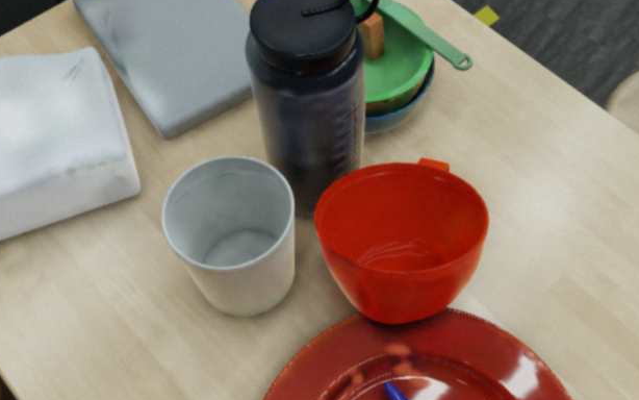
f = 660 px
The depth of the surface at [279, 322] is 57.2cm.
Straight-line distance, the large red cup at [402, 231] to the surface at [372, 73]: 18.6cm.
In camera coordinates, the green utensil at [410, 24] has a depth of 64.7cm.
